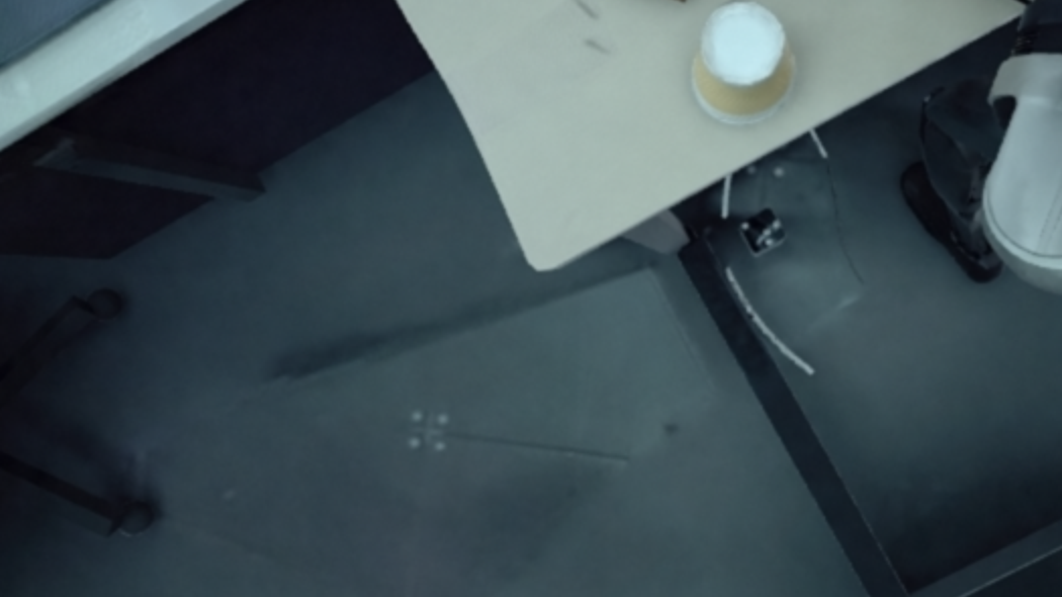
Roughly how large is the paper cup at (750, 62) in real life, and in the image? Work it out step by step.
Actual size ~ 7.2 cm
Endpoints: (693, 62), (797, 62)
Size in the image = 797 - 693 = 104 px
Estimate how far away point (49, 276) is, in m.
1.54
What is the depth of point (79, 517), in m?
1.42
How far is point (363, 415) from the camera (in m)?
1.47
